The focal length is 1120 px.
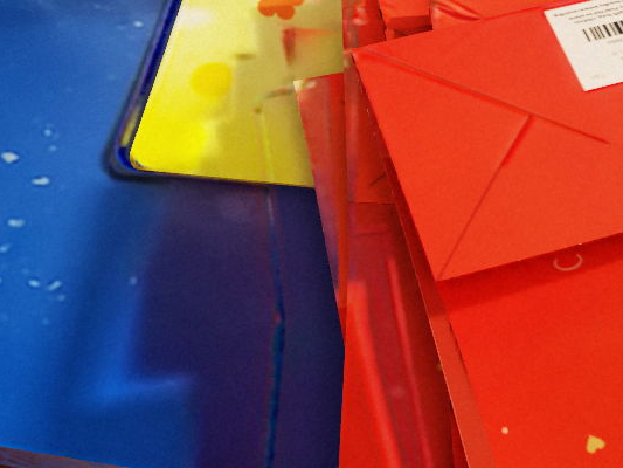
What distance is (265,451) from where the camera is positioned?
456 millimetres

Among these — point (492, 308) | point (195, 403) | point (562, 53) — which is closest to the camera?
point (492, 308)

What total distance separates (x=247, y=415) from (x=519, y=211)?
0.486 feet

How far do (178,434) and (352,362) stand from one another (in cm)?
8.6

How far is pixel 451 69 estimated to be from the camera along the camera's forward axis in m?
0.443

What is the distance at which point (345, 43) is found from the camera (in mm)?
499

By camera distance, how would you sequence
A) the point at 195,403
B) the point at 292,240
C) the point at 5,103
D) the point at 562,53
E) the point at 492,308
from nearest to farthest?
1. the point at 492,308
2. the point at 562,53
3. the point at 195,403
4. the point at 292,240
5. the point at 5,103

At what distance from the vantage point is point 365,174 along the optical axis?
465 millimetres

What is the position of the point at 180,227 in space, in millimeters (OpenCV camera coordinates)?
(-60, -3, 509)

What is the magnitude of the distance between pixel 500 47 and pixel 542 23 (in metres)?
0.021

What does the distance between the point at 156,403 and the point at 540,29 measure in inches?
8.67

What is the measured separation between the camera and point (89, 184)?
52.4 centimetres

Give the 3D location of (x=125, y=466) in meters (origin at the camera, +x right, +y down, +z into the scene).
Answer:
(-0.076, 0.095, 0.458)

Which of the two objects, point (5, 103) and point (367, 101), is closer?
point (367, 101)

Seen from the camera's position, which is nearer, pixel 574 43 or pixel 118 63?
pixel 574 43

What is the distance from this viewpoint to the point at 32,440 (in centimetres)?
46.6

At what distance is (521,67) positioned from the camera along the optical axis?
43.8 cm

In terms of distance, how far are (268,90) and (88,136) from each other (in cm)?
8.9

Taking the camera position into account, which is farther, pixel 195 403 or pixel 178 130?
pixel 178 130

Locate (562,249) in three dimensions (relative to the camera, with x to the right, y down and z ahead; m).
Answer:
(0.089, 0.006, 0.399)

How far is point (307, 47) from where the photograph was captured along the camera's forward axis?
0.545 meters

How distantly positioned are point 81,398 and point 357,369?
4.95 inches

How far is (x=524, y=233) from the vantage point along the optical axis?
0.387 metres
